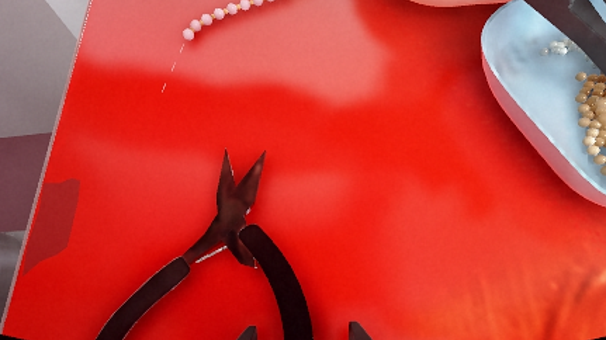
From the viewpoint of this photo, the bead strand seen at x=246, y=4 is 20.3 centimetres away.
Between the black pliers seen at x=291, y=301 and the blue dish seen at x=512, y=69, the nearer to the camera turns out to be the black pliers.
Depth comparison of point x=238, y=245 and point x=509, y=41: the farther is point x=509, y=41.
